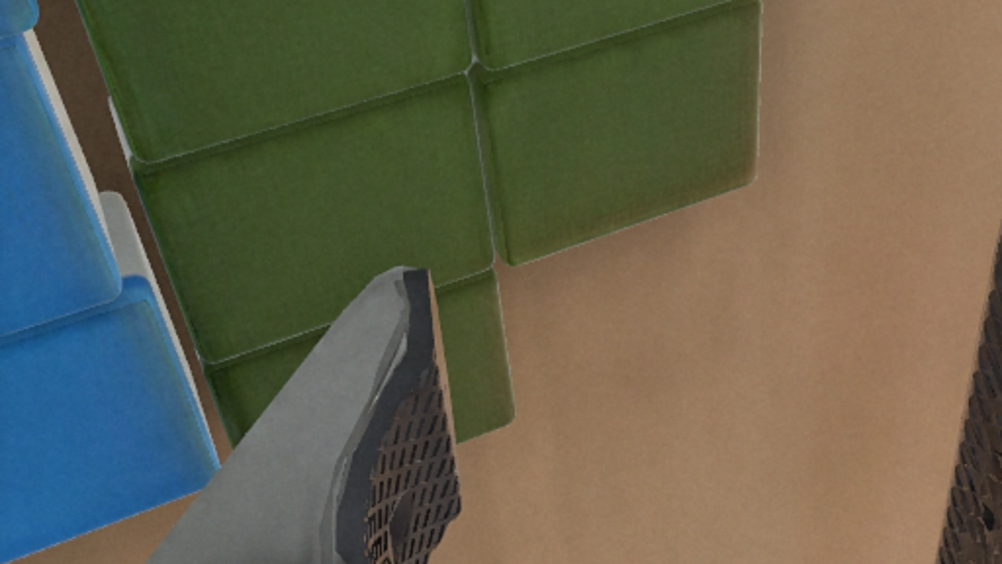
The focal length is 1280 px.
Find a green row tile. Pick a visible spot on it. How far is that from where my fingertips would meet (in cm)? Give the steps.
Where the fingertips would meet: at (705, 291), depth ~ 13.1 cm
Green row tile: at (294, 190), depth ~ 13.7 cm
Forward = object depth - fingertip depth = 13.7 - 13.1 = 0.6 cm
Right of the fingertips ~ -4.3 cm
Down from the fingertips ~ -1.0 cm
Total distance = sqrt(forward**2 + right**2 + down**2) = sqrt(0.6**2 + (-4.3)**2 + (-1.0)**2) = 4.5 cm
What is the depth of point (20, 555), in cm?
14.5
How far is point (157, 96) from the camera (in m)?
0.12
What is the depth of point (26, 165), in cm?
11.8
